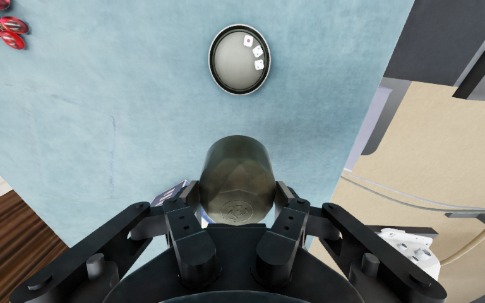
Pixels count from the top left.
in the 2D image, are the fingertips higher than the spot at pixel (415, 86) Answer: no
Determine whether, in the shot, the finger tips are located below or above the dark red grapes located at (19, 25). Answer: below
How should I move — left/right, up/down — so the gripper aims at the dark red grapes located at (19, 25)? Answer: 268 mm to the left, 181 mm up
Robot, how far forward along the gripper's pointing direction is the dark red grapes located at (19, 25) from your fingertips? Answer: 84 mm
